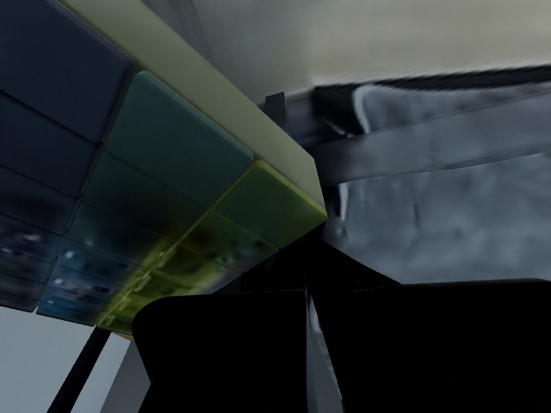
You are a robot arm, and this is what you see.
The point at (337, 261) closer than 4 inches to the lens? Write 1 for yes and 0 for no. 1
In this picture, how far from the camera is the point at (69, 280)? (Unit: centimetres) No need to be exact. About 10 centimetres.
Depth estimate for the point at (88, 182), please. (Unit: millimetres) Somewhere near 68 millimetres.
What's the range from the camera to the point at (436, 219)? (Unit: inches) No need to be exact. 9 inches.
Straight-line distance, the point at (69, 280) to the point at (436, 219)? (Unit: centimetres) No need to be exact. roughly 30 centimetres
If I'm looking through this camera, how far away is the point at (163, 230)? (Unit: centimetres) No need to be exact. 8 centimetres, roughly.
